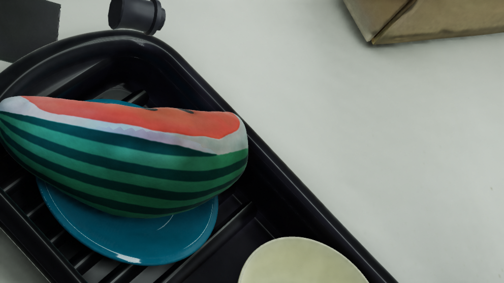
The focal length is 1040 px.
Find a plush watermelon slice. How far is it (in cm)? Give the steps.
Location: (53, 139)
Endpoints: (6, 150), (244, 170)
Size in pixels = sqrt((244 - 6)^2 + (170 - 150)^2) = 239 px
Actual size ≈ 11.8 cm
Distance from the camera = focal length * actual size / size in pixels = 1040 * 11.8 / 239 = 51.3 cm
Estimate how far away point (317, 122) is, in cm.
62.6
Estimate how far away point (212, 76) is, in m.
0.606
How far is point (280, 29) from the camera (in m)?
0.656
